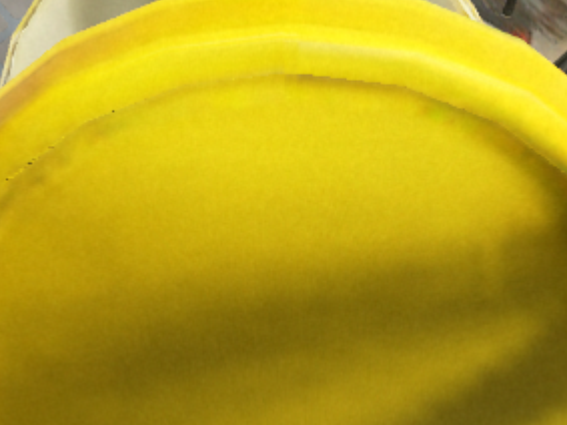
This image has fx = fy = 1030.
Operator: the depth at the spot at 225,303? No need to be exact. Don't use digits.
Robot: eleven centimetres
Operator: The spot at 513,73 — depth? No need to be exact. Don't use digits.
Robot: nine centimetres
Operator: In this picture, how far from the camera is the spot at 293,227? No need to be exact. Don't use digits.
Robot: ten centimetres
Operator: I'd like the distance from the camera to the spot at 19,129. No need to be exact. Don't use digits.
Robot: nine centimetres
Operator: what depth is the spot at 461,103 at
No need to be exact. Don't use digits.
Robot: nine centimetres
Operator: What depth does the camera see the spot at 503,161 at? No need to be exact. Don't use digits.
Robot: ten centimetres
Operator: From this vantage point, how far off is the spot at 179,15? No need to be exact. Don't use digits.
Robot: nine centimetres
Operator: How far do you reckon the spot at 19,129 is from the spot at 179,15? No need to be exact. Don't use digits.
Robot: two centimetres
